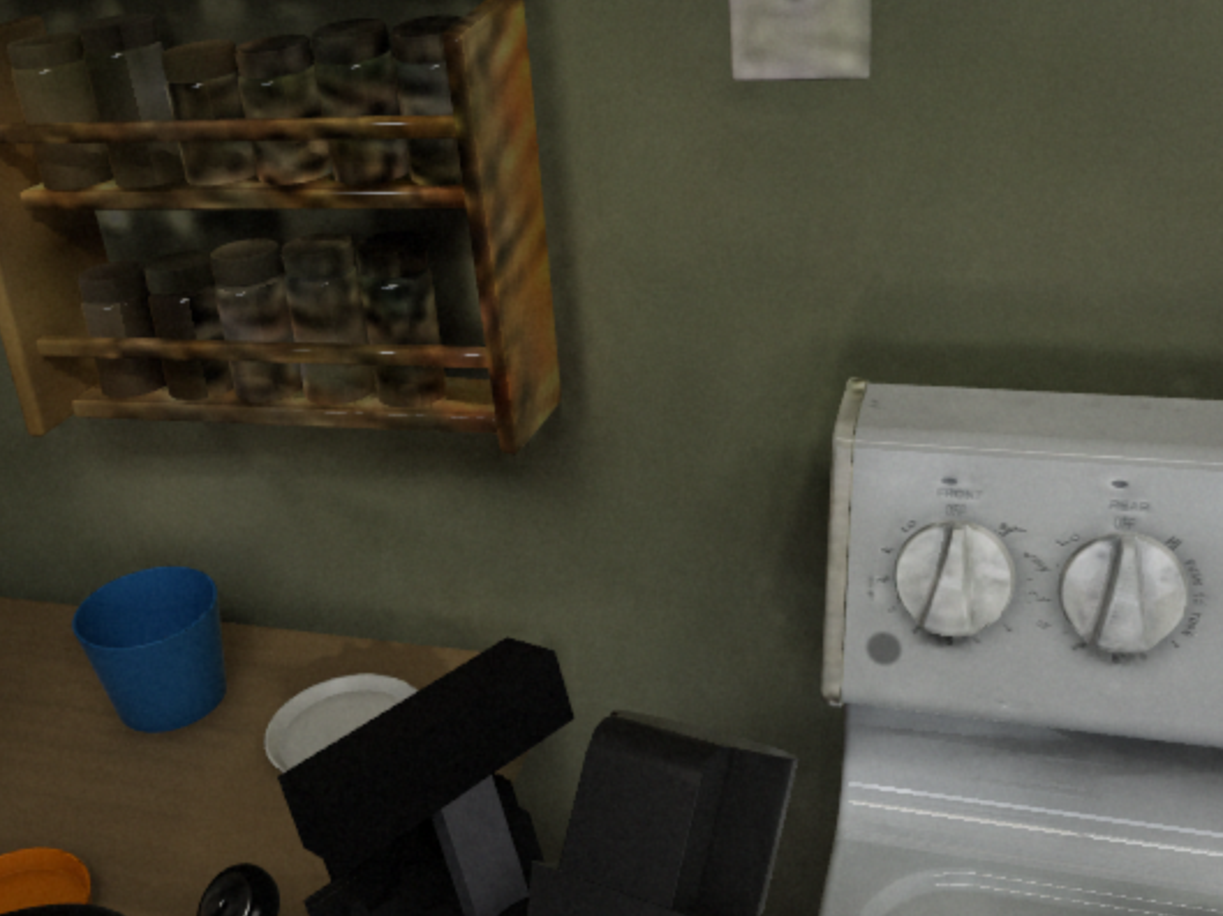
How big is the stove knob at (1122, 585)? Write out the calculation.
Actual size ≈ 5.2 cm
Edges: (1122, 532), (1122, 651)
Apparent size = 651 - 532 = 119 px
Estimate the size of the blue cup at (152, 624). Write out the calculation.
Actual size ≈ 11.0 cm
Edges: (127, 574), (199, 718)
Apparent size = √((199 - 127)² + (718 - 574)²) = 161 px
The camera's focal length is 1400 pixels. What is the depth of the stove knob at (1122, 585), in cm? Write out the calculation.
Distance = focal length × actual size / apparent size = 1400 × 5.2 / 119 = 61.2 cm
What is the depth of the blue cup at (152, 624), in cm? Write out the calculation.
Distance = focal length × actual size / apparent size = 1400 × 11.0 / 161 = 95.7 cm
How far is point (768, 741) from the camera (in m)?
0.925
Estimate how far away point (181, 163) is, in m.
0.793
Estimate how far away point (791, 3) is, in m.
0.682
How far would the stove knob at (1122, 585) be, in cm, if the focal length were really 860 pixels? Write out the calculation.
Distance = focal length × actual size / apparent size = 860 × 5.2 / 119 = 37.6 cm
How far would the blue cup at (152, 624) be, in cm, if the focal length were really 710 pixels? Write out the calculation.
Distance = focal length × actual size / apparent size = 710 × 11.0 / 161 = 48.5 cm
